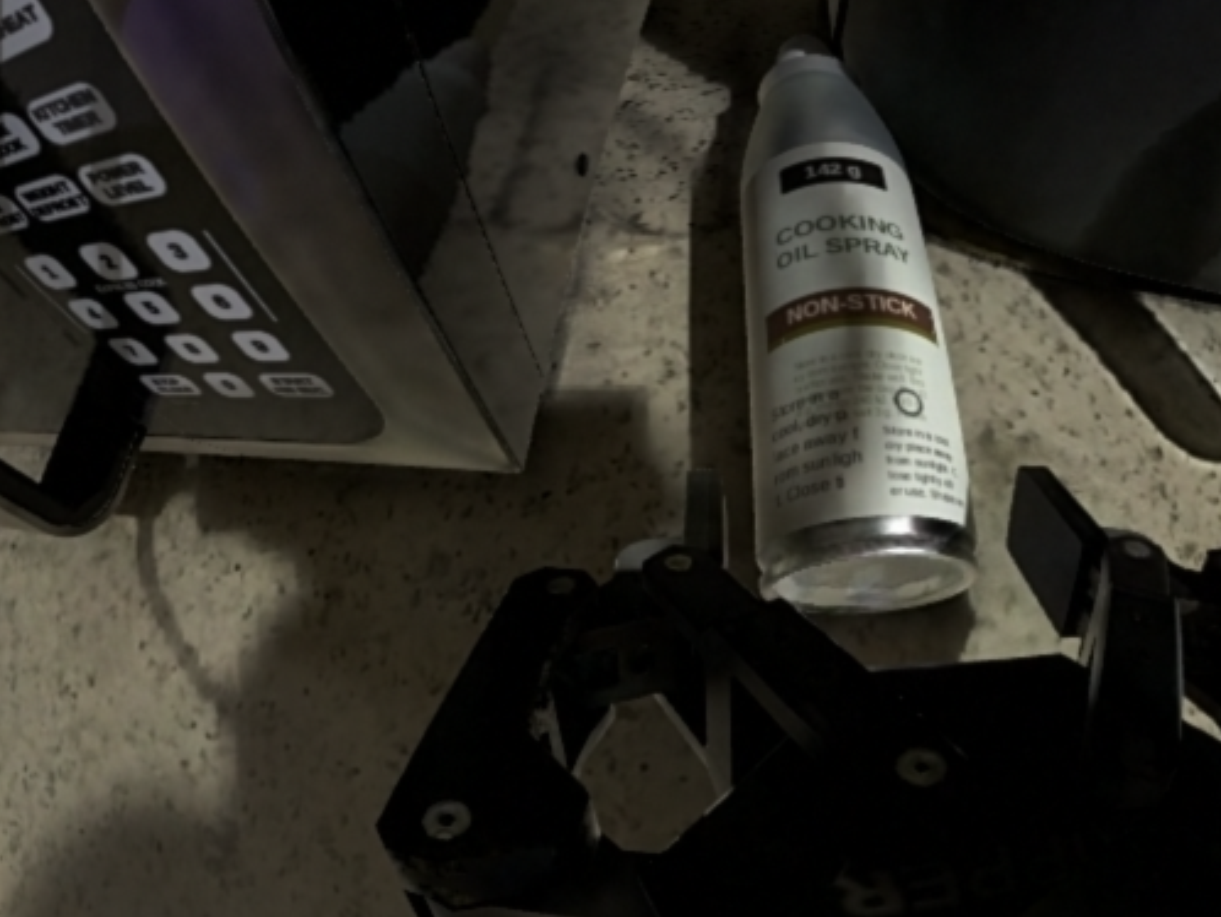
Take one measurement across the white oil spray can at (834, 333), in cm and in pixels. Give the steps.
Actual span ~ 4.9 cm
Opposite edges: (747, 340), (941, 326)
Span in pixels = sqrt((941 - 747)**2 + (340 - 326)**2) = 195 px
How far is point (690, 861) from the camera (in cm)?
7.4
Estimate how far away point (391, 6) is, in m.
0.089
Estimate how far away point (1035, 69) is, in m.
0.165
